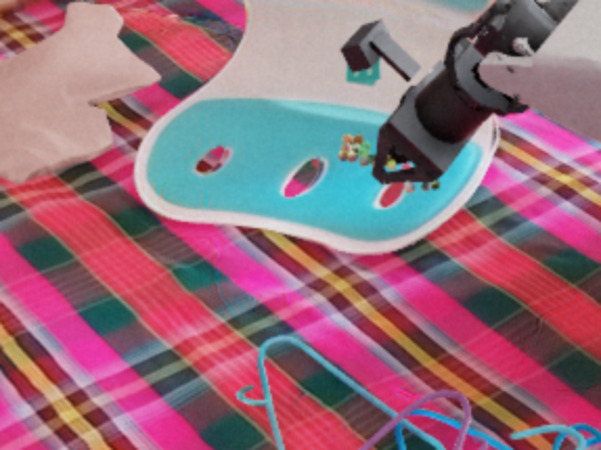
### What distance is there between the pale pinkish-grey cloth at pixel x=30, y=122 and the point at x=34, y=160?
Straight-line distance, the pale pinkish-grey cloth at pixel x=30, y=122 to the point at x=34, y=160: 0.2 ft.

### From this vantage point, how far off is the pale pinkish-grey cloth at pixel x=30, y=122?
From the lens, the pale pinkish-grey cloth at pixel x=30, y=122 is about 5.1 ft away.

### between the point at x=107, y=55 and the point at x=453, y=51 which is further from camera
Depth comparison of the point at x=107, y=55 and the point at x=453, y=51: the farther is the point at x=107, y=55.

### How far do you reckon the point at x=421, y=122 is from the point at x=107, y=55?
Going straight from the point at x=421, y=122 to the point at x=107, y=55 covers 1.8 ft.

